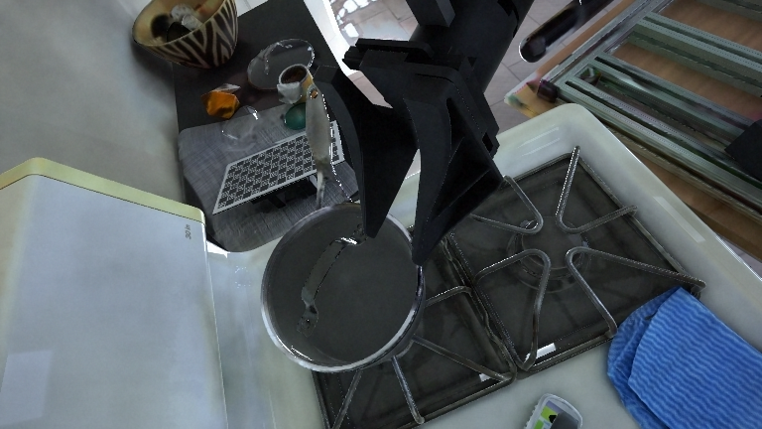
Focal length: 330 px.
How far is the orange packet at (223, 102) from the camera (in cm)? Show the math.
Actual size: about 8.5 cm
Opposite edges: (206, 111), (236, 96)
Apparent size = sqrt((236 - 206)^2 + (111 - 96)^2) = 34 px
Distance = focal length * actual size / apparent size = 330 * 8.5 / 34 = 82.5 cm
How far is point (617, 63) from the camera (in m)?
0.588
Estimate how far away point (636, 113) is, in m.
0.537
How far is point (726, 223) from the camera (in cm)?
47.4
